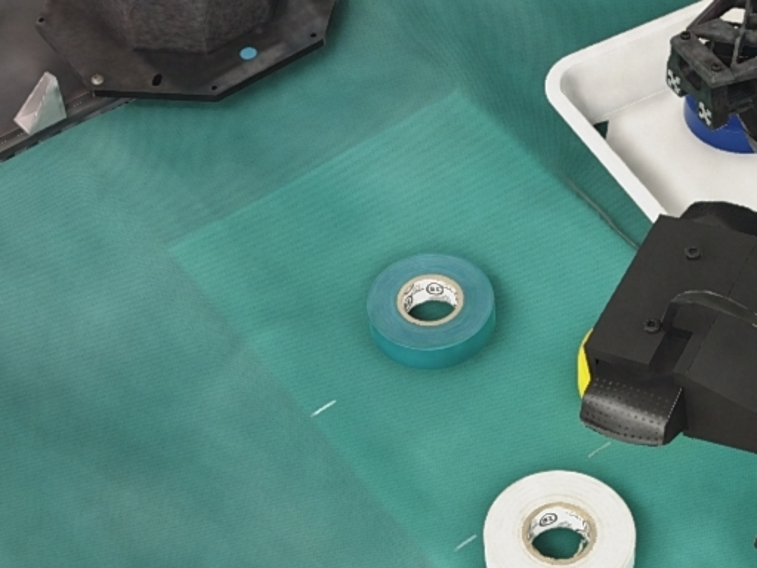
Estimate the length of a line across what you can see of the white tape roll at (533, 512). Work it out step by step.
True size ≈ 7.4 cm
Edges: (486, 519), (632, 519)
Size in the image = 632 - 486 = 146 px
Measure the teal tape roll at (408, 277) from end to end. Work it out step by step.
True size ≈ 7.2 cm
Edges: (368, 311), (495, 311)
Size in the image = 495 - 368 = 127 px
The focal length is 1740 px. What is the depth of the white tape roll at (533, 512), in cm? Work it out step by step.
Distance from the camera = focal length * true size / size in the image = 1740 * 7.4 / 146 = 88.2 cm
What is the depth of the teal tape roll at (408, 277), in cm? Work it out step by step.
Distance from the camera = focal length * true size / size in the image = 1740 * 7.2 / 127 = 98.6 cm
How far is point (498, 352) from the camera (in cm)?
98.4
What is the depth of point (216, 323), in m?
1.023
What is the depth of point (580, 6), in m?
1.192
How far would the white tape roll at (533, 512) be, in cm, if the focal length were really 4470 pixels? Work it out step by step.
Distance from the camera = focal length * true size / size in the image = 4470 * 7.4 / 146 = 226.6 cm
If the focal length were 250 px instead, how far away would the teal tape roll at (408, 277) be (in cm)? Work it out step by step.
Distance from the camera = focal length * true size / size in the image = 250 * 7.2 / 127 = 14.2 cm
